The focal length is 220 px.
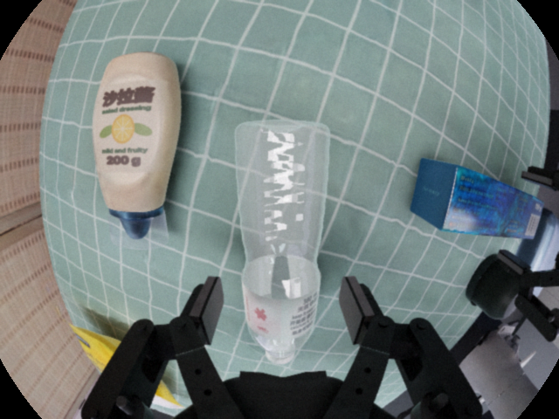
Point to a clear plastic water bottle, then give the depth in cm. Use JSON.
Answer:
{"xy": [287, 224], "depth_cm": 11.8}

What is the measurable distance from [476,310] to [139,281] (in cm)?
48.4

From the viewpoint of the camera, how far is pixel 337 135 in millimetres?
158

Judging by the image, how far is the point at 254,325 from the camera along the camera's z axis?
150mm

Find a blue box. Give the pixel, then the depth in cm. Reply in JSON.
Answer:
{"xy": [513, 213], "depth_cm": 12.6}

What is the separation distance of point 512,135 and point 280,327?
1.099ft

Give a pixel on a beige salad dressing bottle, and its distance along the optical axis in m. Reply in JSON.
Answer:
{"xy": [148, 142], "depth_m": 0.120}

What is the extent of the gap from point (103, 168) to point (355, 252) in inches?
8.58

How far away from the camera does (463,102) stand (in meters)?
0.14

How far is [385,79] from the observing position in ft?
0.47

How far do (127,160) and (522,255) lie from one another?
659 mm

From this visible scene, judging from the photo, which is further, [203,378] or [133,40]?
[133,40]

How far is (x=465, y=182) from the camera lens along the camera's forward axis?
0.12 metres

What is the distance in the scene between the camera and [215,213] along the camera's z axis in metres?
0.18

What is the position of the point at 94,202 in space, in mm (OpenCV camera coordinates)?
(-194, -7, 172)

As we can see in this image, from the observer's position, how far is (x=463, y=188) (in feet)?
0.39

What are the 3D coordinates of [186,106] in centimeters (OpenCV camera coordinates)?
(-7.4, -8.2, 15.0)

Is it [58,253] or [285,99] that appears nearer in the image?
[285,99]

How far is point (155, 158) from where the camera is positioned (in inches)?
5.02
